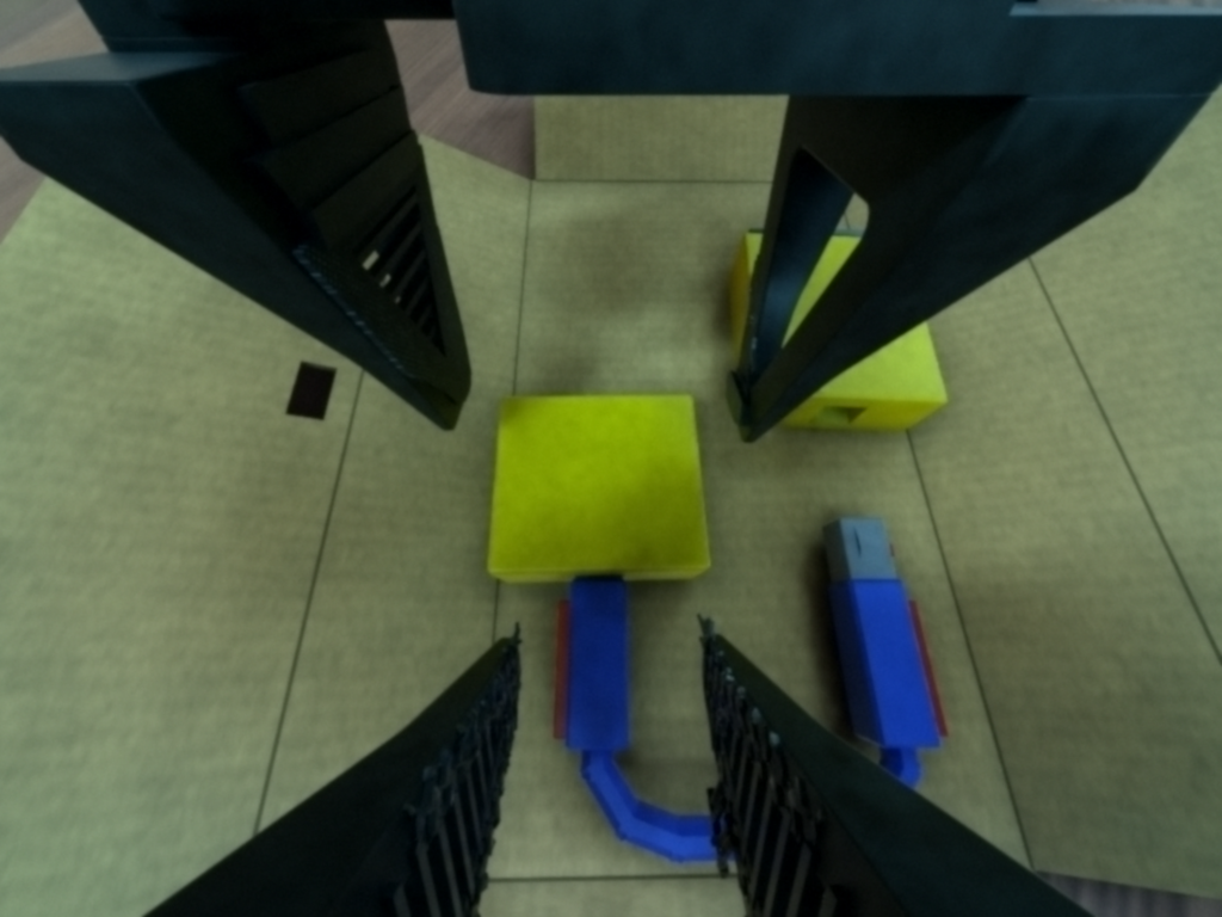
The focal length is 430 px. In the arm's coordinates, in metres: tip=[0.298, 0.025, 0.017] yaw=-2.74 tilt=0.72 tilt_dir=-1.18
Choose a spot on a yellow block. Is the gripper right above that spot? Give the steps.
Yellow block: pixel (618, 471)
Spot straight below the gripper: (609, 655)
Error right in the image ≈ 0.002 m
Error up in the image ≈ 0.050 m
Image right, in the arm's axes = (cos(yaw), sin(yaw)) = (cos(-2.74), sin(-2.74)) = (-0.920, -0.391)
Image up, in the arm's axes = (-sin(yaw), cos(yaw)) = (0.391, -0.920)
Move = error right * image right + error up * image up = 0.002 * (-0.920, -0.391) + 0.050 * (0.391, -0.920) = (0.018, -0.047) m
Goal = tip + move = (0.298, 0.025) + (0.018, -0.047) = (0.316, -0.022) m
Distance to move = sqrt(0.018^2 + (-0.047)^2) = 0.050 m
Lined up (within 0.02 m)? 0.050 >= 0.02, so no
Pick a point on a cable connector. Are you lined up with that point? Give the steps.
Cable connector: pixel (865, 621)
Spot straight below the gripper: (609, 655)
Error right in the image ≈ 0.071 m
Error up in the image ≈ 0.008 m
Image right, in the arm's axes = (cos(yaw), sin(yaw)) = (cos(-2.74), sin(-2.74)) = (-0.920, -0.391)
Image up, in the arm's axes = (-sin(yaw), cos(yaw)) = (0.391, -0.920)
Move = error right * image right + error up * image up = 0.071 * (-0.920, -0.391) + 0.008 * (0.391, -0.920) = (-0.062, -0.035) m
Goal = tip + move = (0.298, 0.025) + (-0.062, -0.035) = (0.236, -0.010) m
Distance to move = sqrt((-0.062)^2 + (-0.035)^2) = 0.071 m
Lined up (within 0.02 m)? 0.071 >= 0.02, so no
